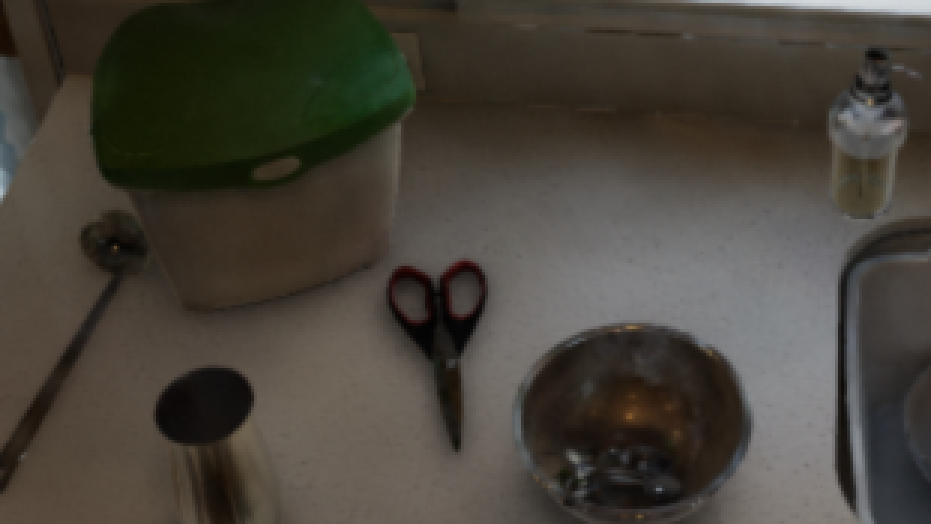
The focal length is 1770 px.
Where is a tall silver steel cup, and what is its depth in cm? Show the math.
Position in the image: (240, 462)
Edges: (171, 479), (268, 448)
Size in pixels = √((268 - 171)² + (479 - 448)²) = 102 px
Physical size ≈ 7.7 cm
Depth = focal length × physical size / size in pixels = 1770 × 7.7 / 102 = 133.6 cm
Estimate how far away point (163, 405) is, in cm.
137.1
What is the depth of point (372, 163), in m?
1.58
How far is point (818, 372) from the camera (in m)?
1.59
